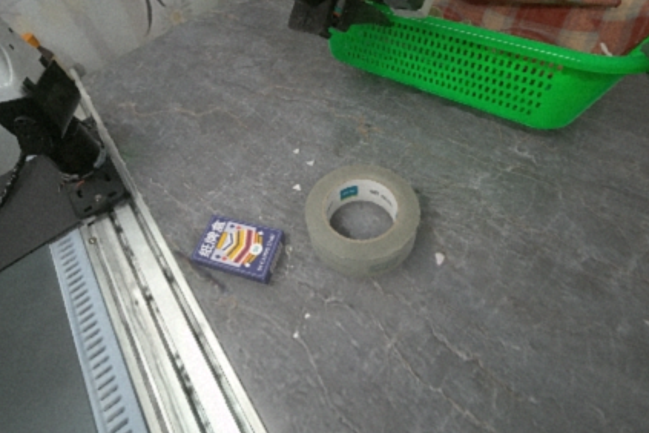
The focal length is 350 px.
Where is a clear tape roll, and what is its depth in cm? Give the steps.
Position in the image: (322, 201)
Endpoints: (305, 221), (418, 221)
Span in the image = 418 - 305 = 113 px
Physical span ≈ 11.1 cm
Depth = focal length · physical span / span in the image = 350 · 11.1 / 113 = 34.4 cm
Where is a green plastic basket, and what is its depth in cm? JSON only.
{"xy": [573, 79], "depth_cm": 31.7}
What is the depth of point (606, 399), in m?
0.268
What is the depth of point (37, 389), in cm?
34.7
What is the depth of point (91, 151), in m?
0.479
